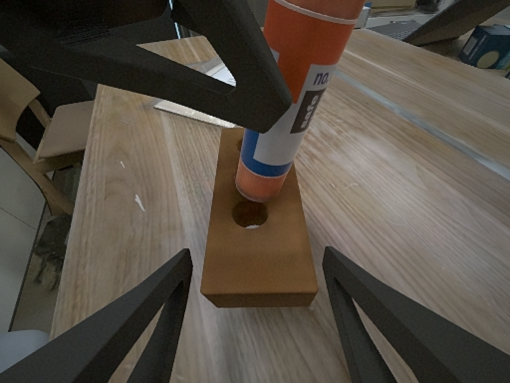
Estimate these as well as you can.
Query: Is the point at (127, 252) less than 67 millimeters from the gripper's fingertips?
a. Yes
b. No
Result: b.
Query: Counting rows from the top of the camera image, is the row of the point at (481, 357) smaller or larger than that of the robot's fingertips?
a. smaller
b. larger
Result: b.
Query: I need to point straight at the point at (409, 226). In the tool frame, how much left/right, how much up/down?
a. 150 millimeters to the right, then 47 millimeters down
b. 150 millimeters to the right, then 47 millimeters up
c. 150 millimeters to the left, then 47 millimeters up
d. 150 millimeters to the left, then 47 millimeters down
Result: a.
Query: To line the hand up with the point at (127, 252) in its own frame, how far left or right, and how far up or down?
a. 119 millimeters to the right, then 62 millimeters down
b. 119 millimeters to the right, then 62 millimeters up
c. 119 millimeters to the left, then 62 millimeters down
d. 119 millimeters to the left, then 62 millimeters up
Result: c.
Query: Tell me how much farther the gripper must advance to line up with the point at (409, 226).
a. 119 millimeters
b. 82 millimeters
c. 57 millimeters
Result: b.
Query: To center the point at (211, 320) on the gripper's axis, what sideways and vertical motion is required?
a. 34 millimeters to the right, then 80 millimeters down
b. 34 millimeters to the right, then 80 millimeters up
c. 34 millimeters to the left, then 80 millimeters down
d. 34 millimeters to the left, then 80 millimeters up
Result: c.
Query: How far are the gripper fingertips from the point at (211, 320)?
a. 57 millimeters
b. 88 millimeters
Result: b.
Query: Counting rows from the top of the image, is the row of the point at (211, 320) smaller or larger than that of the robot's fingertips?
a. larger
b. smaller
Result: a.
